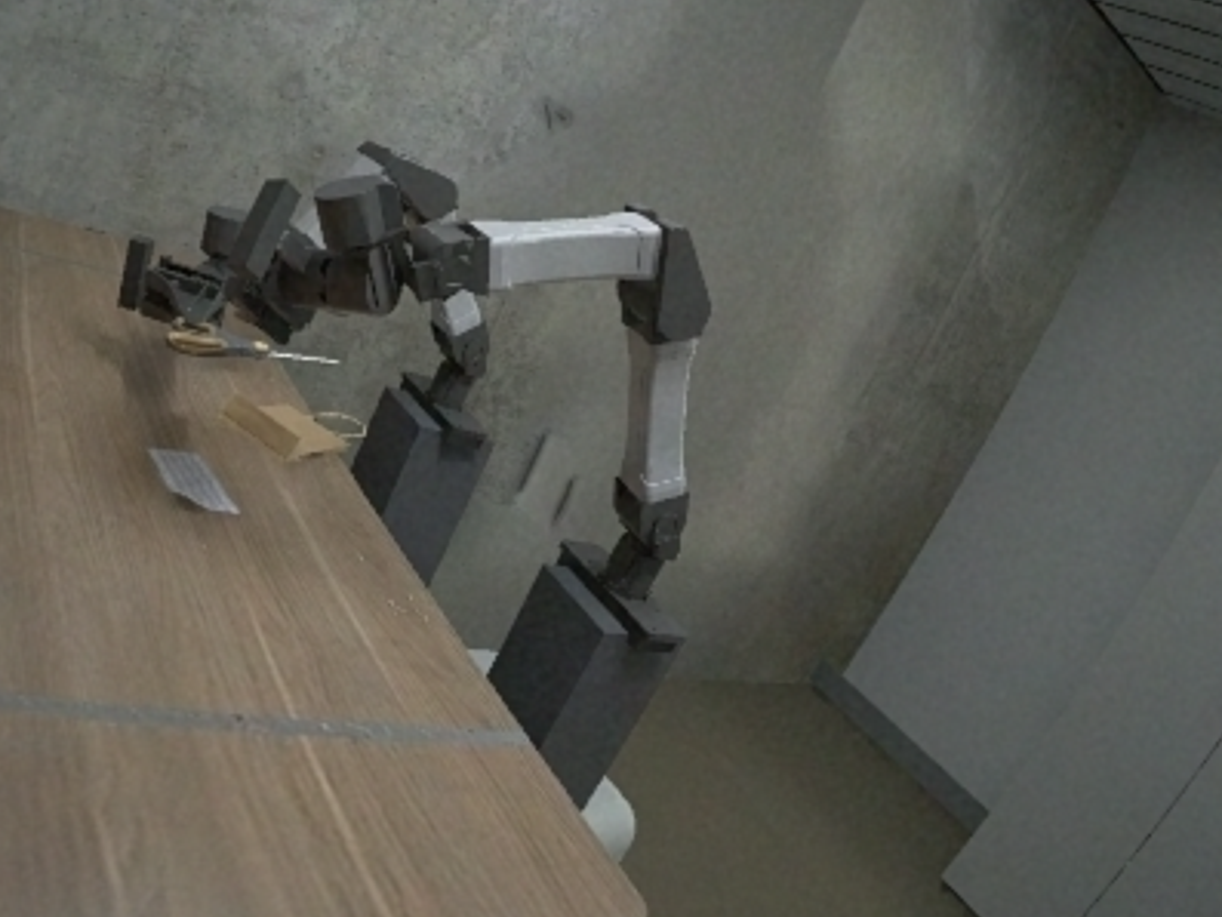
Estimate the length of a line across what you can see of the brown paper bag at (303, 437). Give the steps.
Actual size ≈ 15.8 cm
Endpoints: (228, 423), (350, 446)
Size in the image = sqrt((350 - 228)^2 + (446 - 423)^2) = 124 px
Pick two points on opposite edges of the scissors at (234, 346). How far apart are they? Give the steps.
Actual size ≈ 18.8 cm
Endpoints: (166, 333), (330, 366)
Size in the image = sqrt((330 - 166)^2 + (366 - 333)^2) = 167 px
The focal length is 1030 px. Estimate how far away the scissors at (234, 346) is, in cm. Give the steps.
Distance from the camera = focal length * actual size / size in the image = 1030 * 18.8 / 167 = 116.0 cm
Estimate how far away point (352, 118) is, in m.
1.793
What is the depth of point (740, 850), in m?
2.365
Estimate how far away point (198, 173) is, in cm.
170.8
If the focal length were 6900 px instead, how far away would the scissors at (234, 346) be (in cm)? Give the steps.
Distance from the camera = focal length * actual size / size in the image = 6900 * 18.8 / 167 = 776.8 cm
